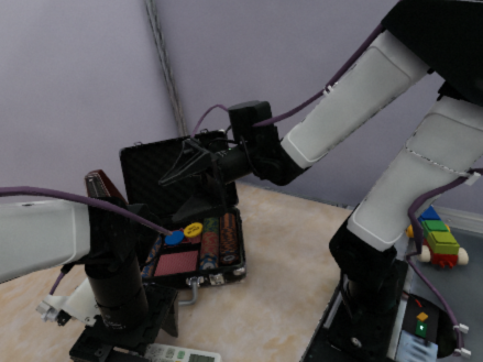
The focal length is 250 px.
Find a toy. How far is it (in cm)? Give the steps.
Pixel: (442, 243)
Endpoints: (442, 254), (444, 232)
Span in the image = √((444 - 442)² + (254 - 232)²) = 22 px
Physical span ≈ 3.7 cm
Distance = focal length × physical span / span in the image = 250 × 3.7 / 22 = 42.0 cm
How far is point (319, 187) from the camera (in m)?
0.750
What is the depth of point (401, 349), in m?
0.336
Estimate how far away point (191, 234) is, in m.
0.603
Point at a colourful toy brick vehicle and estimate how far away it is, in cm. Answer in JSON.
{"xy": [431, 255], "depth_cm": 43.1}
